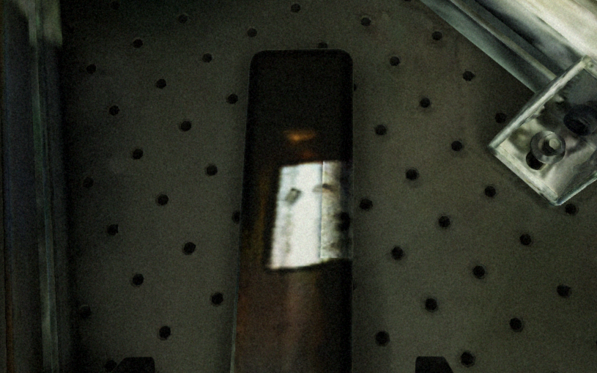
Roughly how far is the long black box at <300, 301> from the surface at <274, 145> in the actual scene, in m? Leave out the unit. 0.059
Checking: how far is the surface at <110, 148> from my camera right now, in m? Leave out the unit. 0.187
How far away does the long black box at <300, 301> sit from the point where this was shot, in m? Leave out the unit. 0.142
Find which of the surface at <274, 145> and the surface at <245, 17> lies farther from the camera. surface at <245, 17>
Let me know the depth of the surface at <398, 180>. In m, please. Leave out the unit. 0.175
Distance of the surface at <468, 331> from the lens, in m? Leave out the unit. 0.161
